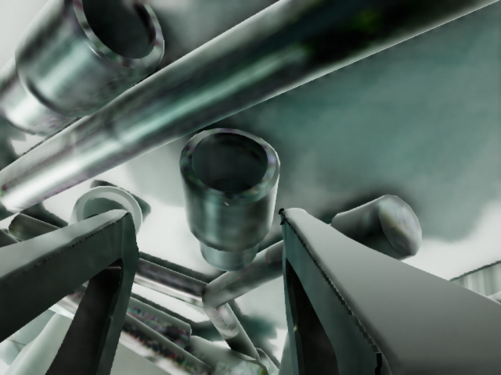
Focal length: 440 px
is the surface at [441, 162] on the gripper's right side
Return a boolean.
True
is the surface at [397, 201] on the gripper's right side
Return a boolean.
True
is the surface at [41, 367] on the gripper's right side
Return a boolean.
False
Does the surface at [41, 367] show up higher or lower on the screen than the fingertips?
The surface at [41, 367] is lower in the image.
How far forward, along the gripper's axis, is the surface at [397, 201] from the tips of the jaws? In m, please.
Roughly 0.009 m ahead of the tips.
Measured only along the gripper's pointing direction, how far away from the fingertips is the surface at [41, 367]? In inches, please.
Approximately 2.6 in.
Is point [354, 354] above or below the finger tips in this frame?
In the frame, point [354, 354] is below the finger tips.
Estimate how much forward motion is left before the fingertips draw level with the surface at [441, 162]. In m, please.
Around 0.006 m forward.
